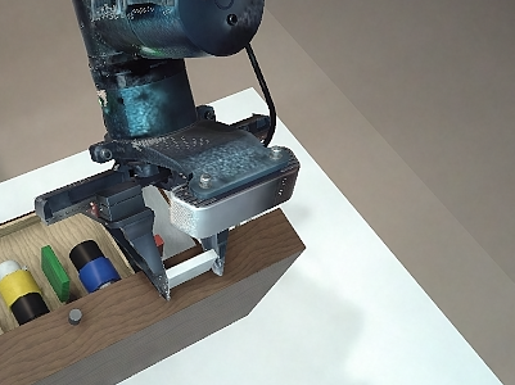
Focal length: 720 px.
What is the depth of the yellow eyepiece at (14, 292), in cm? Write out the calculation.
Physical span ≈ 3.1 cm
Edges: (2, 299), (35, 282)
Span in pixels = sqrt((35 - 2)^2 + (299 - 282)^2) = 37 px
Depth = focal length * physical span / span in pixels = 720 * 3.1 / 37 = 60.3 cm
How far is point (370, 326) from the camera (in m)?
0.772
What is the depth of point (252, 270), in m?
0.516
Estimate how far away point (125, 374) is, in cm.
58.6
